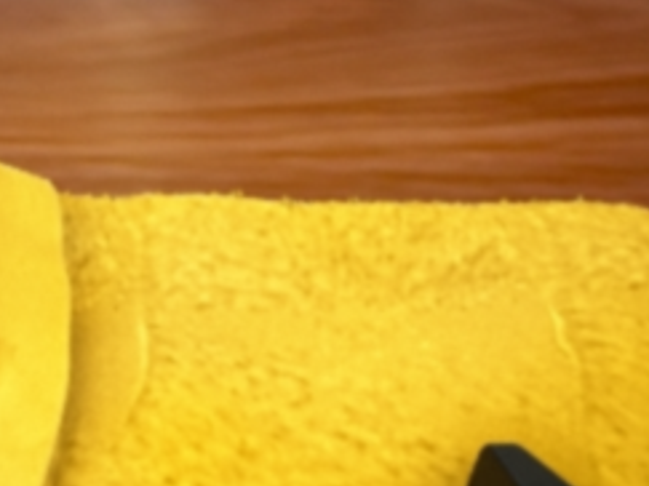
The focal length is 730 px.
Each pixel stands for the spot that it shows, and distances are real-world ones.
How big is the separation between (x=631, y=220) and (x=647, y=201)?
0.056 m

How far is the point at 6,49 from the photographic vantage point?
0.648ft

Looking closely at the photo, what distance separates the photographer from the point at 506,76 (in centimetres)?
22.3

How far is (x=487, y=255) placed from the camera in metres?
0.134

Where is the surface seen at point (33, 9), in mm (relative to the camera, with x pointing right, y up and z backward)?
(-88, 71, -213)

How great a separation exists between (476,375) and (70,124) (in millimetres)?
116

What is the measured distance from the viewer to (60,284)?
10.9 cm

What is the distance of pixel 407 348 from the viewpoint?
0.414ft

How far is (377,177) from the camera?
18.5 centimetres

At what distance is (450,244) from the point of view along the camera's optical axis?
0.133 metres

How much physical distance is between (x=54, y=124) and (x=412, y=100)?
0.095 m

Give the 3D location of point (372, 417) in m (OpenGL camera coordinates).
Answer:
(0.007, -0.028, -0.120)

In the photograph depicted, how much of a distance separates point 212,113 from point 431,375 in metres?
0.099

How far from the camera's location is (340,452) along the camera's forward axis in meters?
0.115

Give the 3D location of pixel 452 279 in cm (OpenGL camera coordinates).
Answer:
(2.0, -0.6, -13.2)

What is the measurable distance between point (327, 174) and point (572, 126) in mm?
68

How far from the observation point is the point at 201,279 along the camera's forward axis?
121mm
